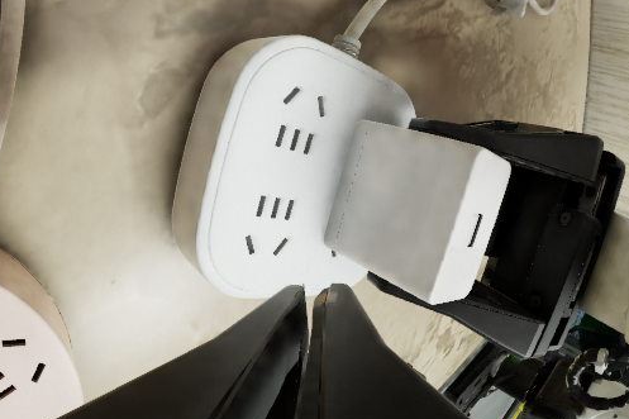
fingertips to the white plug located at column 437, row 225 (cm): 6
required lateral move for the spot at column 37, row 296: left
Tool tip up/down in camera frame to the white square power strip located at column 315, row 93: up
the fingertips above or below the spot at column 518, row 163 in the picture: below
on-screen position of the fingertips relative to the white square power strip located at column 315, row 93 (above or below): below
